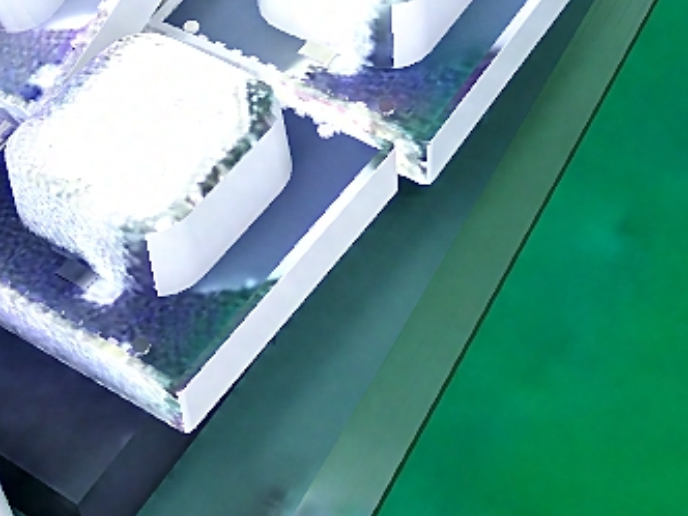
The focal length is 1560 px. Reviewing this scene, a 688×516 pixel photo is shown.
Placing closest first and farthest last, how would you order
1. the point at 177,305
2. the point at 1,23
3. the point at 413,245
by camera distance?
the point at 177,305 → the point at 1,23 → the point at 413,245

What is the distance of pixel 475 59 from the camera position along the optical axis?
0.403 metres

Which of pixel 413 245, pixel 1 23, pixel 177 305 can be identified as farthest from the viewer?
pixel 413 245

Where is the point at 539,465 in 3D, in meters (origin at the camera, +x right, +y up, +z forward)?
(0.047, -0.050, 0.378)

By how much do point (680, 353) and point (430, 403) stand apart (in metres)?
0.066

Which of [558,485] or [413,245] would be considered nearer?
[558,485]

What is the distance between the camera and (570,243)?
42.0 centimetres

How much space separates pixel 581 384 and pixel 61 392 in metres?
0.128

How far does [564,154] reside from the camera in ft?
1.427

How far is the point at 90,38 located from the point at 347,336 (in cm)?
9.9

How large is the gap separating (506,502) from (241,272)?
83mm

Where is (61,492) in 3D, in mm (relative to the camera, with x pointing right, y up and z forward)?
(-62, -51, 344)

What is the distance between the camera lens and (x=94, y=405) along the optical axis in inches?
14.09

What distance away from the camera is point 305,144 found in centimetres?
38.6

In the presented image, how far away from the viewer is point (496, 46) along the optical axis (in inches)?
15.91

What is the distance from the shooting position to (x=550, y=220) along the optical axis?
1.397ft

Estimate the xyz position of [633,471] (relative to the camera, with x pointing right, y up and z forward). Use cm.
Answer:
(6.9, -5.1, 37.5)

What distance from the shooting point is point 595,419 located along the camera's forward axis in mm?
385

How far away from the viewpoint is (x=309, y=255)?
0.366 meters

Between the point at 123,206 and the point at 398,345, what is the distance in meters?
0.088

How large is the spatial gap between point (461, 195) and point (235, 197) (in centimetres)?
8.9

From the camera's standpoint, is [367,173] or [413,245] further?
[413,245]
